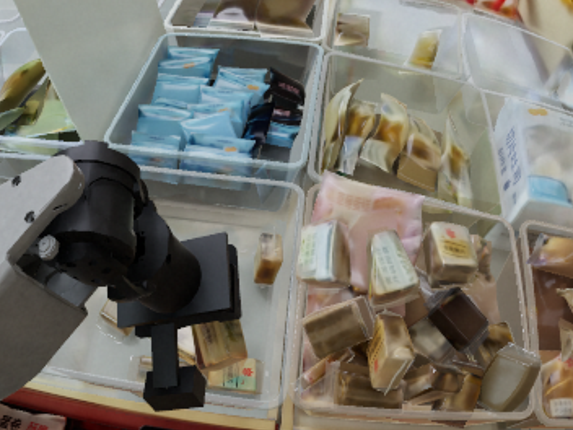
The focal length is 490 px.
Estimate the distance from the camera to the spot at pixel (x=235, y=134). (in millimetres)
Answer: 774 mm
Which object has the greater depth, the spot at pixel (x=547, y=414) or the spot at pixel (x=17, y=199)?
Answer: The spot at pixel (x=547, y=414)
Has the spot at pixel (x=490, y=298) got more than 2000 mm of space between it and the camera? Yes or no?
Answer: No
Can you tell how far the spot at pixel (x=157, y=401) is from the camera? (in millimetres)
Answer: 340 mm
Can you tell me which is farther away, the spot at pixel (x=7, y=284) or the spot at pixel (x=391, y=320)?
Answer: The spot at pixel (x=391, y=320)
